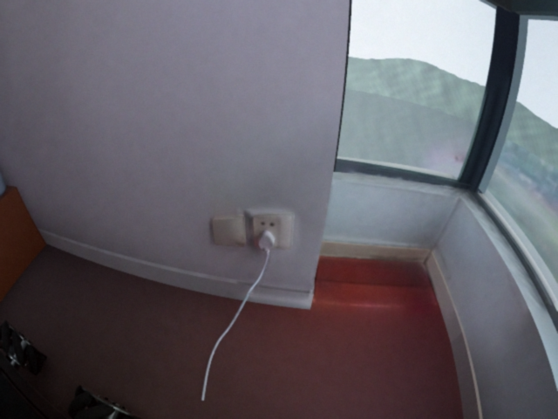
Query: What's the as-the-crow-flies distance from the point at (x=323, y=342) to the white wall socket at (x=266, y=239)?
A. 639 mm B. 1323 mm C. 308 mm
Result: C
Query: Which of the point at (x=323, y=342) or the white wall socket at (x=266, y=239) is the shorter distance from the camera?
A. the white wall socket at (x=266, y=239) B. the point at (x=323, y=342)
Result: A
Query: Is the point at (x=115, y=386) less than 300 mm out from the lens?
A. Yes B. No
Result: B
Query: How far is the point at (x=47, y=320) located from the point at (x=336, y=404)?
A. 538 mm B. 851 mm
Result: B
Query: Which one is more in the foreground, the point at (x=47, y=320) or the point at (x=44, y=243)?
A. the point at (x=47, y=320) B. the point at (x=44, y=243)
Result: A
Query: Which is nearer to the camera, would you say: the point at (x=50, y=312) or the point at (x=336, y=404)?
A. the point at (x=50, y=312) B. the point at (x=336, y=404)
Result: B
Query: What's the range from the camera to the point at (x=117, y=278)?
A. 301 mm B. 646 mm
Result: B
